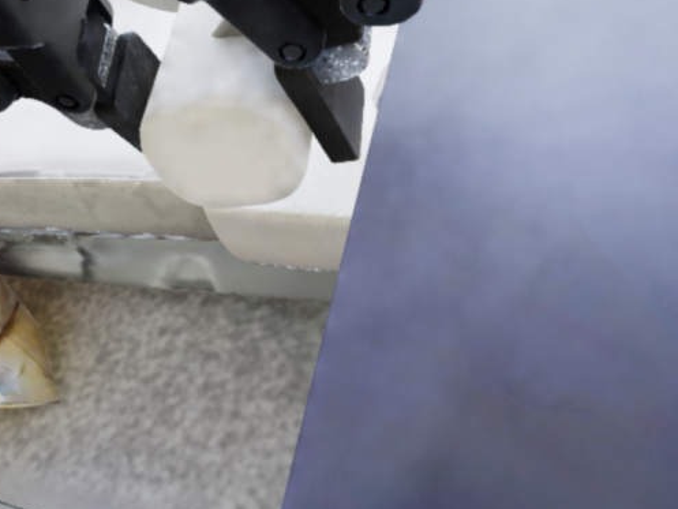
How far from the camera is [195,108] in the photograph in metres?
0.129

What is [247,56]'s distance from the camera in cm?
13.5

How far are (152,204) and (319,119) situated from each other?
2.625 ft

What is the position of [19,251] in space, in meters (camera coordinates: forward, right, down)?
(1.199, -0.657, -0.005)

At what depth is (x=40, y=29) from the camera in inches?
4.62

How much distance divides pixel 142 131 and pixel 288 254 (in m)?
0.733

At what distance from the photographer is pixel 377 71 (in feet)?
2.751

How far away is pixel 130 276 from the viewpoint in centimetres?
117.8

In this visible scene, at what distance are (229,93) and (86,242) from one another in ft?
3.507

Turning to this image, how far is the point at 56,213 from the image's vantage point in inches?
38.39

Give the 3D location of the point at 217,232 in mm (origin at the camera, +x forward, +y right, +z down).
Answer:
(872, -179, -30)

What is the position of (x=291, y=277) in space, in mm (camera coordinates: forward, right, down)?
(1036, -86, 42)

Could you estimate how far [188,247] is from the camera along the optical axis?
1.030m

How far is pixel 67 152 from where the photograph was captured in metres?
0.911

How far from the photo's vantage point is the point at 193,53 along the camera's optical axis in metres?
0.139
